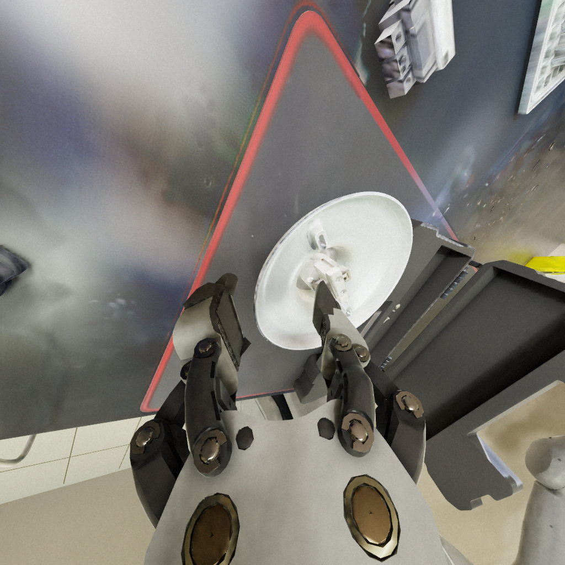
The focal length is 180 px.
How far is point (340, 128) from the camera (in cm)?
12.5
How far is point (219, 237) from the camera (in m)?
0.133
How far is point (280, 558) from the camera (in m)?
0.040
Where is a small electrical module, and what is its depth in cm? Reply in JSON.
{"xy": [423, 41], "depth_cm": 9.8}
